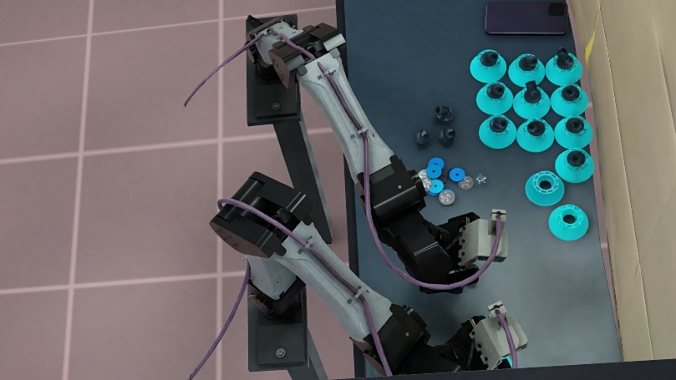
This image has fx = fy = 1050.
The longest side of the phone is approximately 0.14 m.
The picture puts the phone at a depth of 1.89 m.
